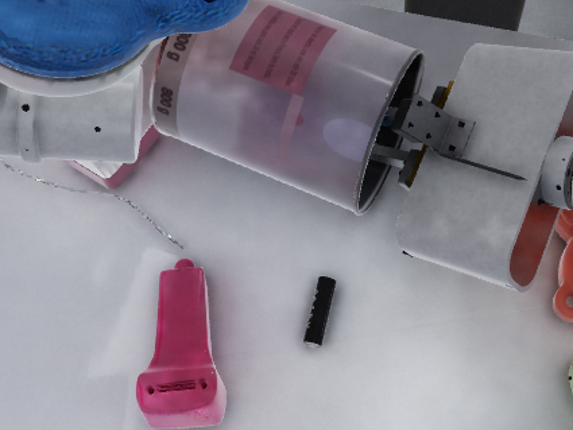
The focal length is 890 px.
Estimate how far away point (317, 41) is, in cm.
61.7
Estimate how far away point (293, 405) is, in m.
0.63
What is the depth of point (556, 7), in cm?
153.0
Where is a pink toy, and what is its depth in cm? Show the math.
Pixel: (181, 372)
Opposite edges: (181, 258), (181, 428)
Apparent size = 428 − 258 = 170 px
Actual size ≈ 12.2 cm
Distance from the camera = focal length × actual size / apparent size = 890 × 12.2 / 170 = 63.9 cm
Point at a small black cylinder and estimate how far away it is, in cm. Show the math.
Pixel: (322, 313)
Opposite edges: (312, 346), (327, 277)
Apparent size = √((327 − 312)² + (346 − 277)²) = 71 px
Actual size ≈ 5.0 cm
Distance from the camera = focal length × actual size / apparent size = 890 × 5.0 / 71 = 62.7 cm
